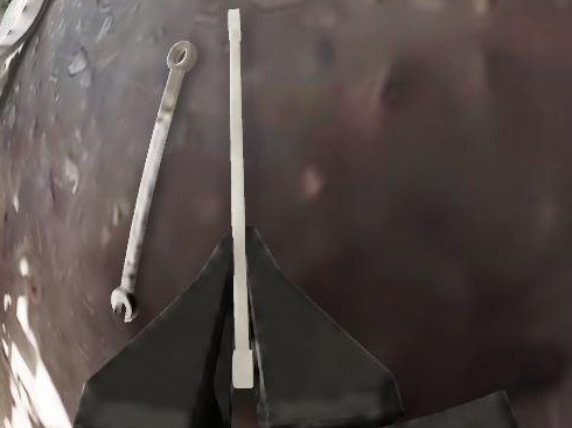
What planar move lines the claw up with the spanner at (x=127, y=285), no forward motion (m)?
0.062m left, 0.059m down.
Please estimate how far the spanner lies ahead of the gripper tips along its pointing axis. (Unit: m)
0.026m.
